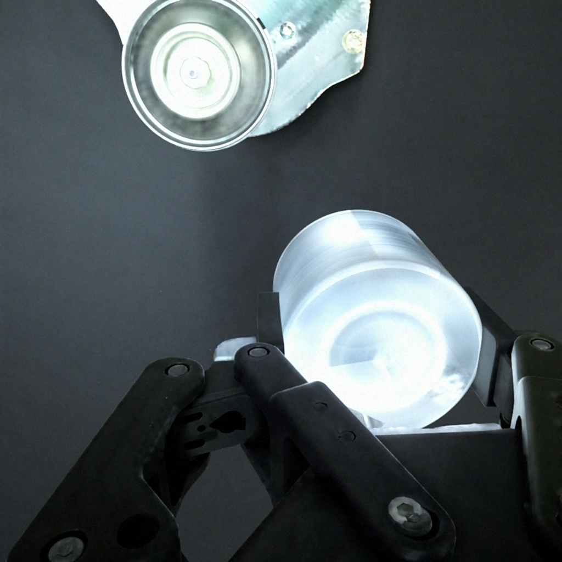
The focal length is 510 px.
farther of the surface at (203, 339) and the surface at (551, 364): surface at (203, 339)
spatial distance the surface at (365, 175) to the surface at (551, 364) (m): 0.302
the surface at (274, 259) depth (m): 0.423
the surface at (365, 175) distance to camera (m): 0.400
